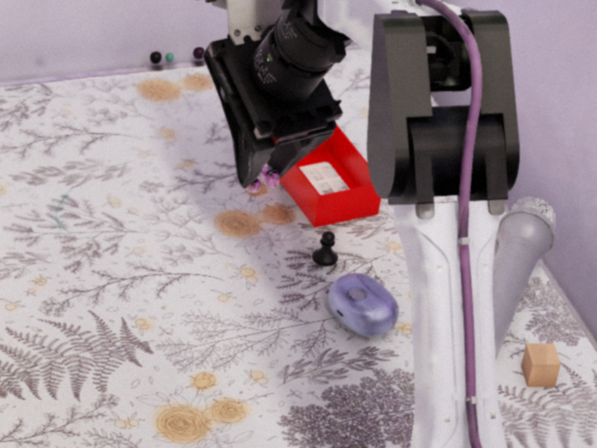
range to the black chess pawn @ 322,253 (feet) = 7
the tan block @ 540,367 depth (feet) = 7
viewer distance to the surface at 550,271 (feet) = 8
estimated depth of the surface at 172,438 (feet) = 7
